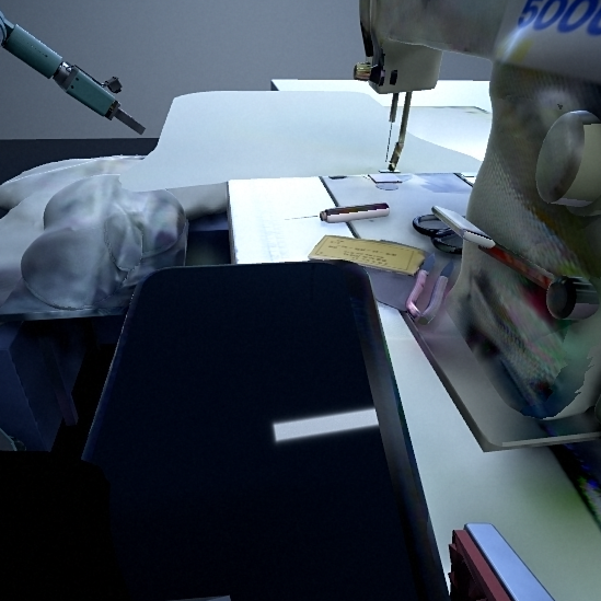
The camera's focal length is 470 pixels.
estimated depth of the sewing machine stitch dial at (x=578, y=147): 0.193 meters
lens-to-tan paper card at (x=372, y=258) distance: 0.392 meters
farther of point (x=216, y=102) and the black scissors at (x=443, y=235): Point (x=216, y=102)
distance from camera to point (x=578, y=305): 0.215 meters
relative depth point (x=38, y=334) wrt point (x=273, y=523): 0.960 meters
